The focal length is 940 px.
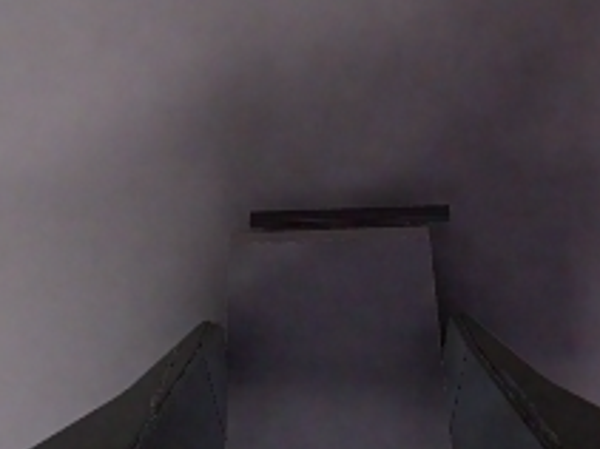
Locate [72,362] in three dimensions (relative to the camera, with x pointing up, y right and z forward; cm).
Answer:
(-2.3, -3.8, 15.8)

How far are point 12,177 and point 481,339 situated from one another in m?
0.071

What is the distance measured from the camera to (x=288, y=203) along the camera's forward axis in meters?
0.139

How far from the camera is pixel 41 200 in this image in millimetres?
141

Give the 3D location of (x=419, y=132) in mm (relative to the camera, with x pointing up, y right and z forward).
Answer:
(13, 17, 132)

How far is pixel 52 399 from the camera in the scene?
0.534 feet

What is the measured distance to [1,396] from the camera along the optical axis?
163 millimetres

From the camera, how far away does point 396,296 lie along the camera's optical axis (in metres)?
0.142

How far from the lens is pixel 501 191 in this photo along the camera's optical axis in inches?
5.39

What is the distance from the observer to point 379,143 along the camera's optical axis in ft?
0.438

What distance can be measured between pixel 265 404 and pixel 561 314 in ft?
0.165

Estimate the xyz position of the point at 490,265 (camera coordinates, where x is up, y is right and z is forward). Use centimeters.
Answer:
(-0.6, 2.9, 14.4)

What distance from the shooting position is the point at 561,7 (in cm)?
12.2

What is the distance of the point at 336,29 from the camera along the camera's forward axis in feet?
0.410
